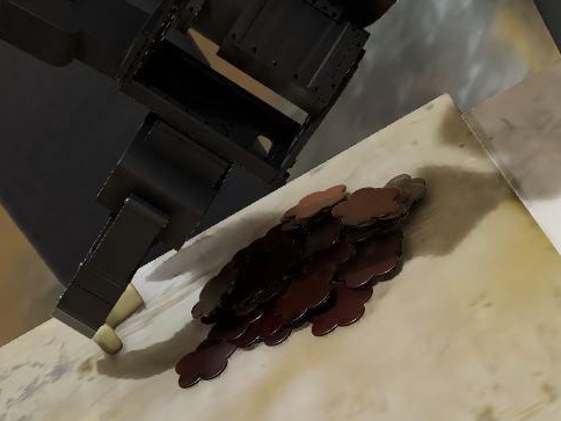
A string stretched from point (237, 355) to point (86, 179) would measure 27.4 centimeters.
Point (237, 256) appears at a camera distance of 98.7 centimeters.
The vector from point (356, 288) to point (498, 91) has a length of 84.2 centimeters.
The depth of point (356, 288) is 89.0 centimeters.
